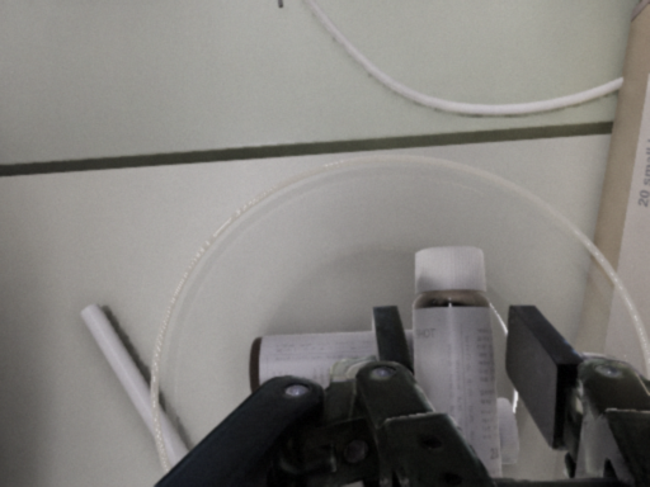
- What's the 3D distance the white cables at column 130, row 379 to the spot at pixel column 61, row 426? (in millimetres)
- About 37 mm
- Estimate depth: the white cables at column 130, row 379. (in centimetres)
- About 20.7 cm
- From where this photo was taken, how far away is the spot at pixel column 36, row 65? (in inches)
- About 9.7 in
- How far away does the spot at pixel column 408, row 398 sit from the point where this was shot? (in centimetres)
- About 11.1 cm
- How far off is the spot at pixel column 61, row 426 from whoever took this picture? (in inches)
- About 8.5 in
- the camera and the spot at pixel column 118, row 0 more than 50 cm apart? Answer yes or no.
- No
